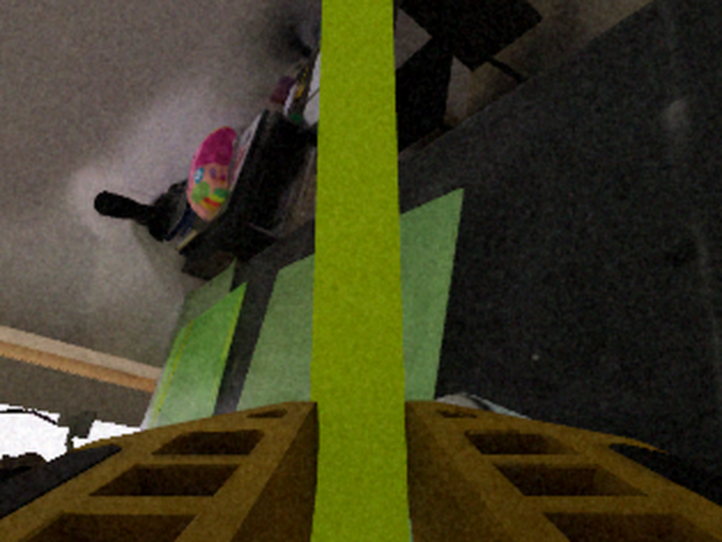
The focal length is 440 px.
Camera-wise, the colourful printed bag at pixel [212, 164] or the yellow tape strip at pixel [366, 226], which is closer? The yellow tape strip
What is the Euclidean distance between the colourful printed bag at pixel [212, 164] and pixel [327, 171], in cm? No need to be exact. 78 cm
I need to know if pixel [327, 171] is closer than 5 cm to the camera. No
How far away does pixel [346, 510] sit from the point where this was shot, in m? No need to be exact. 0.08 m
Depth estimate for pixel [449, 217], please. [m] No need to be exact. 0.35 m
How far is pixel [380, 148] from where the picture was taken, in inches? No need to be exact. 4 in
